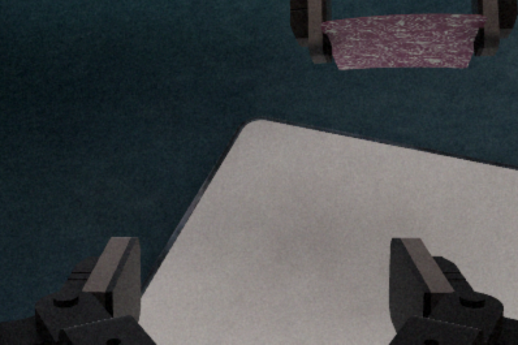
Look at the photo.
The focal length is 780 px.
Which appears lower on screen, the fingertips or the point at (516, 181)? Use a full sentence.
The fingertips are lower in the picture.

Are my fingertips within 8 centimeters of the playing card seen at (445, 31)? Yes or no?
no

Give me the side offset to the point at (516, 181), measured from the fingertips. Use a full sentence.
Lining my fingers up with the point at (516, 181) takes a sideways move of 0.134 meters to the right.

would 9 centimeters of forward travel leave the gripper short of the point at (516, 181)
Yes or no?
yes

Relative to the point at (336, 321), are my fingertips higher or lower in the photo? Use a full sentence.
The fingertips are higher in the photo.

